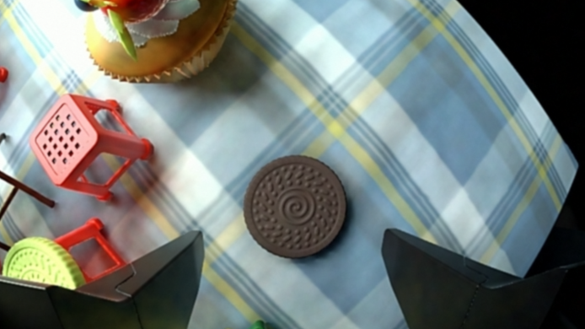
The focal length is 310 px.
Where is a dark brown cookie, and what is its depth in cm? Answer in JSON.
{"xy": [290, 207], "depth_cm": 13.3}
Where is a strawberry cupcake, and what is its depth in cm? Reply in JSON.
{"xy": [131, 6], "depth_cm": 7.5}
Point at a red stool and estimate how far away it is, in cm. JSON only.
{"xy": [67, 178], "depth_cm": 10.3}
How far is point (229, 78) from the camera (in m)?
0.14
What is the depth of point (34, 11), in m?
0.14
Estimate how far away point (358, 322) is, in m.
0.14
